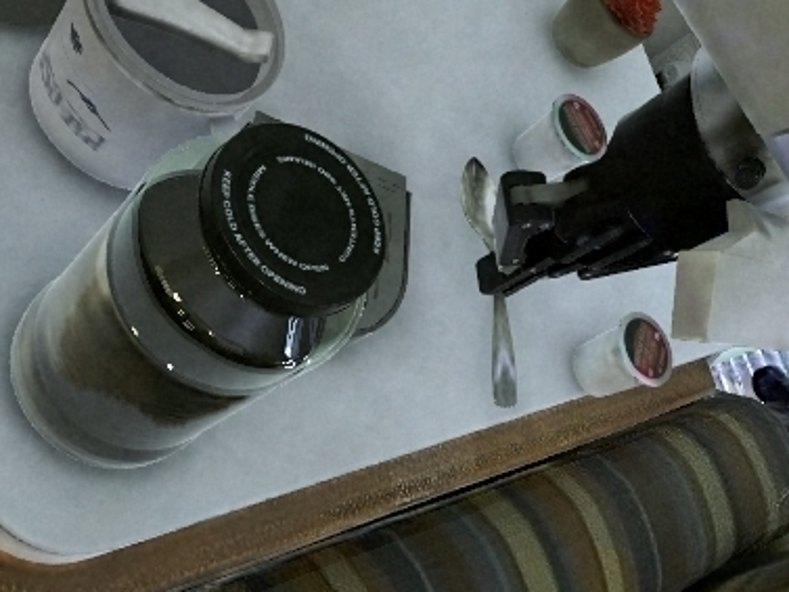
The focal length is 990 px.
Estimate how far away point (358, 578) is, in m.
0.572
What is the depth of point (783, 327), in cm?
41.8
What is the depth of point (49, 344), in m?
0.392
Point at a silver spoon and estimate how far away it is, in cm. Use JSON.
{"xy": [499, 342], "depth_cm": 56.5}
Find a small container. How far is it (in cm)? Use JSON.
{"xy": [599, 30], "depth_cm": 71.3}
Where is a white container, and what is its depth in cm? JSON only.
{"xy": [76, 95], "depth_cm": 43.2}
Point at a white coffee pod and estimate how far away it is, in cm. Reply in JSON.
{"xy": [610, 371], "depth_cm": 62.5}
